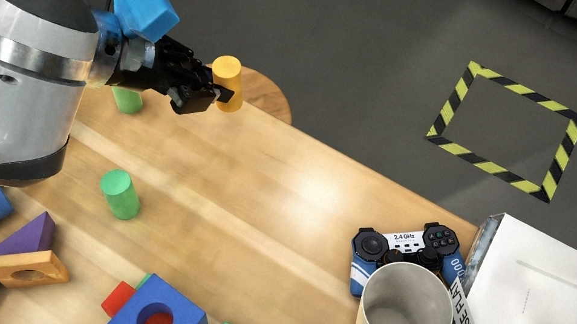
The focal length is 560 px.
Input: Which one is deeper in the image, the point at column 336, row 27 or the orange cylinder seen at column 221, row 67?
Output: the point at column 336, row 27
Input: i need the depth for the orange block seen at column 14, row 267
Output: 0.65 m
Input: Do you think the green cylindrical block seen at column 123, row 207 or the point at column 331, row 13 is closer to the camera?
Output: the green cylindrical block seen at column 123, row 207
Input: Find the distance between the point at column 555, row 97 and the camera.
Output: 2.28 m
